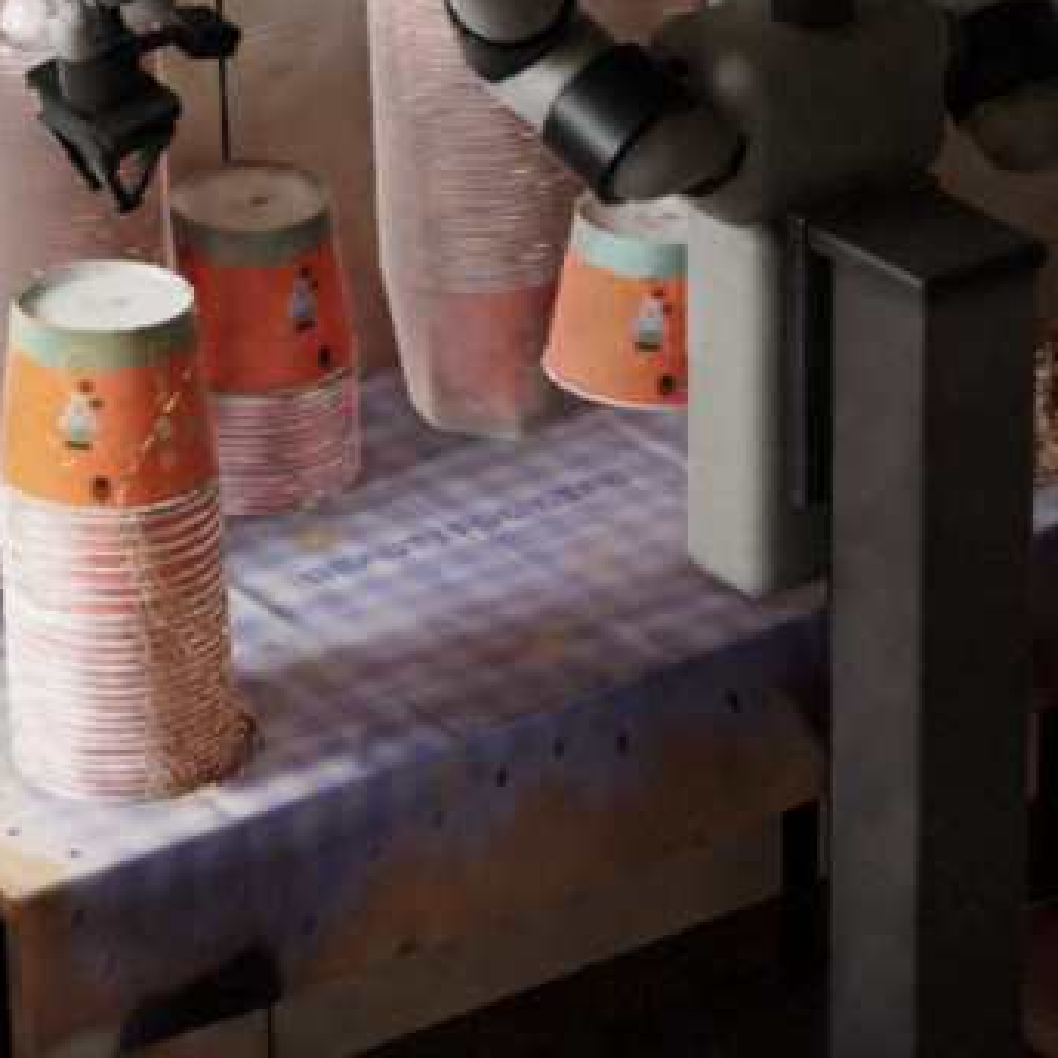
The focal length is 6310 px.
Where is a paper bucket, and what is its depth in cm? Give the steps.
Pixel: (69, 402)
Endpoints: (3, 391), (205, 391)
Span in the image = 205 − 3 = 202 px
Real span ≈ 14.6 cm
Distance from the camera = focal length × real span ÷ span in the image = 6310 × 14.6 ÷ 202 = 456.1 cm
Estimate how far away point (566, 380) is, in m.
4.98
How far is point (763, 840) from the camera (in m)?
5.74
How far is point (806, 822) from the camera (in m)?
5.67
